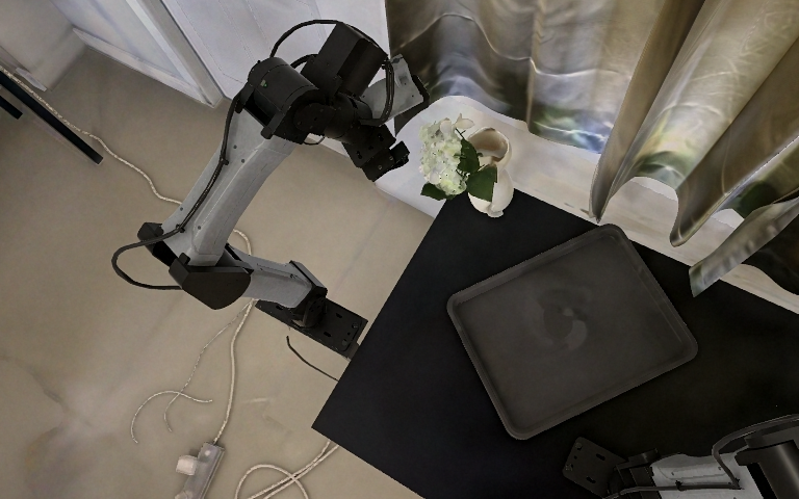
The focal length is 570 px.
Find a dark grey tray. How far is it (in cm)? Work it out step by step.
Pixel: (539, 369)
Edges: (477, 372), (659, 285)
Size in pixels = sqrt((659 - 477)^2 + (372 - 285)^2) = 202 px
Actual size ≈ 36.5 cm
Depth = focal length * actual size / size in pixels = 570 * 36.5 / 202 = 103.0 cm
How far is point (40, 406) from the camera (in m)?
1.85
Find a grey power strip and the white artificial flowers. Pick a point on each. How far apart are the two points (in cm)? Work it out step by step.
Grey power strip: at (198, 472), depth ≈ 168.7 cm
White artificial flowers: at (445, 166), depth ≈ 85.9 cm
Gap across the image ≈ 103.2 cm
Depth gap = 168.7 - 85.9 = 82.8 cm
Total distance = sqrt(gap across the image^2 + depth gap^2) = sqrt(103.2^2 + 82.8^2) = 132.3 cm
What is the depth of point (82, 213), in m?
2.10
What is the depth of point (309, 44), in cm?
146.1
